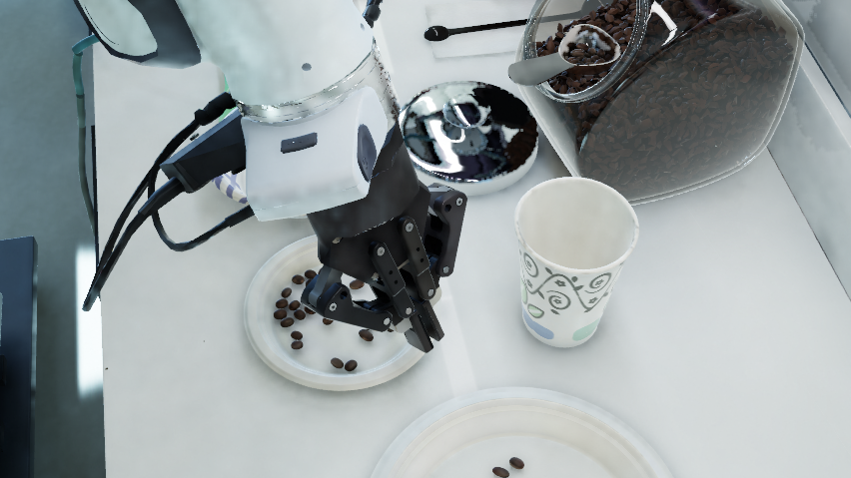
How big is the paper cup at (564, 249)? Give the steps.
True size ≈ 13.0 cm
Edge pixels: (527, 329), (597, 181)
Apparent size = √((597 - 527)² + (329 - 181)²) = 164 px
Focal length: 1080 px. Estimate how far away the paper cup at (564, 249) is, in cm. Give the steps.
Distance = focal length × true size / apparent size = 1080 × 13.0 / 164 = 85.6 cm
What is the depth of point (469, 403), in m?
0.787
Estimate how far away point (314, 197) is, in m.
0.568
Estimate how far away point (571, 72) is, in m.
0.892
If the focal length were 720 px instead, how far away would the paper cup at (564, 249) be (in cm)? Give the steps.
Distance = focal length × true size / apparent size = 720 × 13.0 / 164 = 57.1 cm
